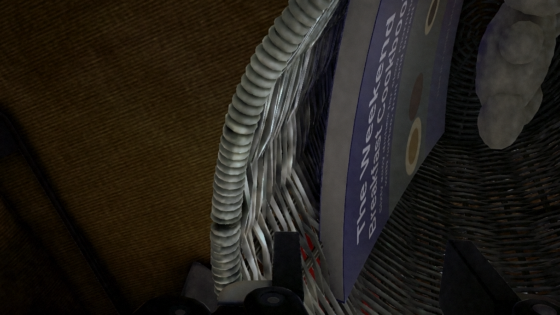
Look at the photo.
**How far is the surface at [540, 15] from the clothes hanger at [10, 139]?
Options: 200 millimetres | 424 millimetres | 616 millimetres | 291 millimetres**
424 millimetres

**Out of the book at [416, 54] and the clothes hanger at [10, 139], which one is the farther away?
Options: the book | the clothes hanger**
the clothes hanger

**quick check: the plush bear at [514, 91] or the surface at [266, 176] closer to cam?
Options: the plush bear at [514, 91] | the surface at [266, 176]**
the surface at [266, 176]

